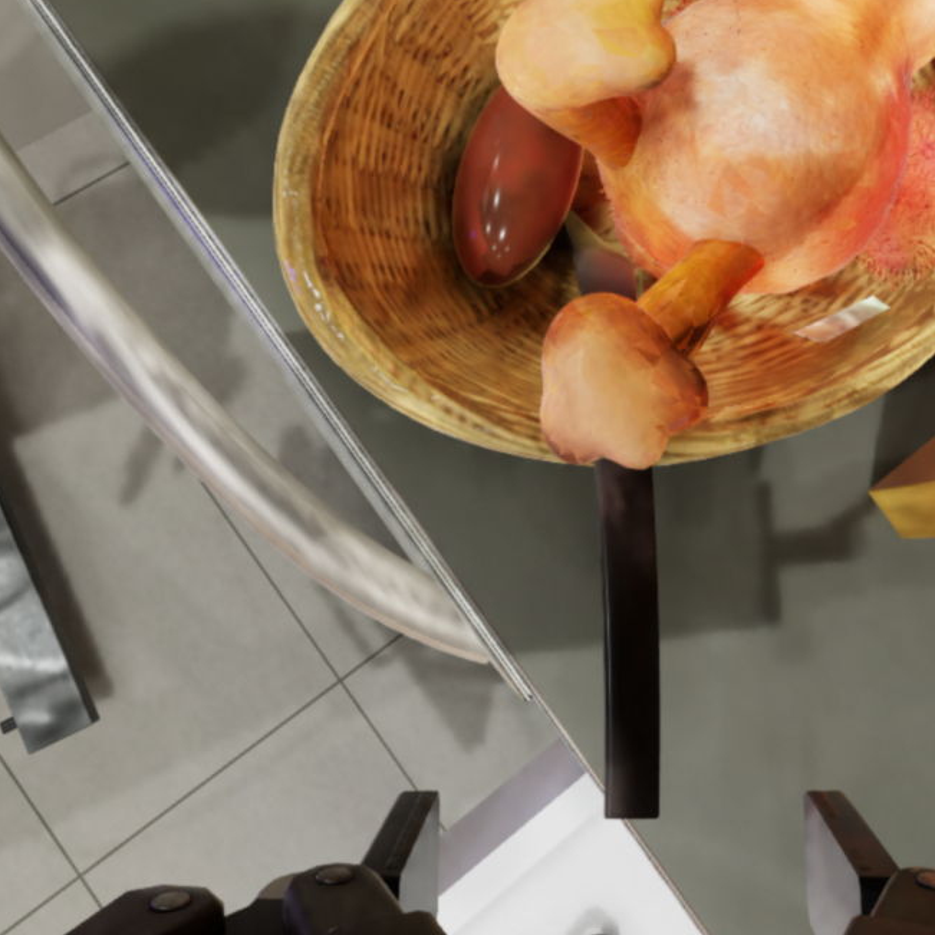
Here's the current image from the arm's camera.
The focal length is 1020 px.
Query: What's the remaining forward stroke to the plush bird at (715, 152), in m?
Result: I'd say 0.031 m.
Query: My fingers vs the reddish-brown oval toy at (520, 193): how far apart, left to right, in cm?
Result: 2.5 cm left or so.
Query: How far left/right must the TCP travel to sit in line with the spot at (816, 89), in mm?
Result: Roughly 45 mm right for the spot at (816, 89).
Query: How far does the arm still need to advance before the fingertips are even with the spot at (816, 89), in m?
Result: 0.037 m in the pointing direction.
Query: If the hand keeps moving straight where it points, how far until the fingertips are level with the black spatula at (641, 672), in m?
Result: Approximately 0.050 m.
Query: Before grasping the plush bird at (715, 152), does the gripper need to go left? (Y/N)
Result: N
